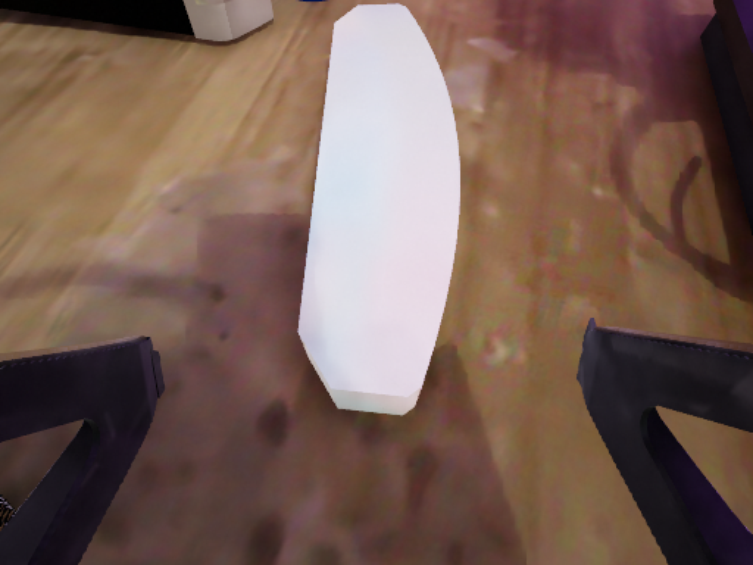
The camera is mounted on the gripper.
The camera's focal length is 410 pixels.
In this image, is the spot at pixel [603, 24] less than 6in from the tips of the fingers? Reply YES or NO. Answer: NO
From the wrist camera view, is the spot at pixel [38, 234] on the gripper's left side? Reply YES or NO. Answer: YES
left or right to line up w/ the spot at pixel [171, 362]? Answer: left
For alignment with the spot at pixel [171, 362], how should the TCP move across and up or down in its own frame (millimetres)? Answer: 73mm left, then 34mm down
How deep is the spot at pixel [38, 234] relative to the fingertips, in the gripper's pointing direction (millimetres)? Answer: about 99mm
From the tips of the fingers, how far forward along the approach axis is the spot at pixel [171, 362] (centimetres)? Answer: about 5.7cm
